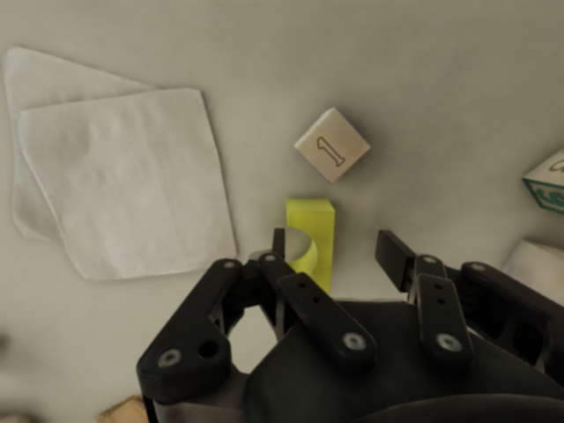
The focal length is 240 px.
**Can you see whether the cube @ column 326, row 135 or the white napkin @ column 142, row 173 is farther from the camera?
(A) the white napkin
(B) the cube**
(A)

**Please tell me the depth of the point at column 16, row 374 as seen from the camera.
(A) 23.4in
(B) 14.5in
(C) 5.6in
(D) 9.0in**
(D)

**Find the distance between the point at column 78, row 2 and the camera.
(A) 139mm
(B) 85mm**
(A)

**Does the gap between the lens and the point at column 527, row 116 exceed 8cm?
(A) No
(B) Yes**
(B)

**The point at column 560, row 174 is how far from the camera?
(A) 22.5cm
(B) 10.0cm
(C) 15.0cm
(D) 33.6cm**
(C)

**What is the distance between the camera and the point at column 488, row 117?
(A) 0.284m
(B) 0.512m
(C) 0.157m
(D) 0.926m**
(C)

